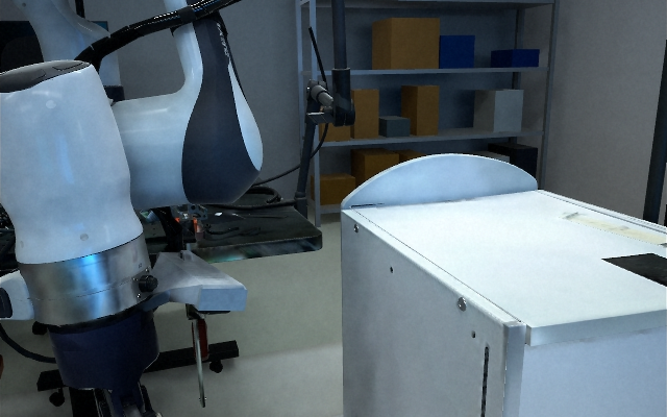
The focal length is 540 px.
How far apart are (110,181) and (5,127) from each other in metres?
0.071

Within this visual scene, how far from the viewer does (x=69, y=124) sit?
0.354 m

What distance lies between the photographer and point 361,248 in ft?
1.734

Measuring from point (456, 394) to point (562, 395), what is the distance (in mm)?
69

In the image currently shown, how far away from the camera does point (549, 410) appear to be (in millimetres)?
334

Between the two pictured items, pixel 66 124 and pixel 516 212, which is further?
pixel 516 212

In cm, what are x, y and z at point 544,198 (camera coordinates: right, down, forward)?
(23.9, -1.1, 61.3)

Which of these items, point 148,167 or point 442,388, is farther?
point 148,167

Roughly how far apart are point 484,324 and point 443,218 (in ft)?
0.724

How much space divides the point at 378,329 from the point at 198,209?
368 mm

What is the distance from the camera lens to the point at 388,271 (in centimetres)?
46.9

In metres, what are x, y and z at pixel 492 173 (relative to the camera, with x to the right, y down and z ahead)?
(0.184, -0.040, 0.628)

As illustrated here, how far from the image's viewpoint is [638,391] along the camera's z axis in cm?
35.4

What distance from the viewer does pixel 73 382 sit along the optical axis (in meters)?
0.394

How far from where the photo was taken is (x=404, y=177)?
596mm

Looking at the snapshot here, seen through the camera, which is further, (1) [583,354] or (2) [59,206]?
(2) [59,206]

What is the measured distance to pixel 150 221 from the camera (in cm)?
75.5
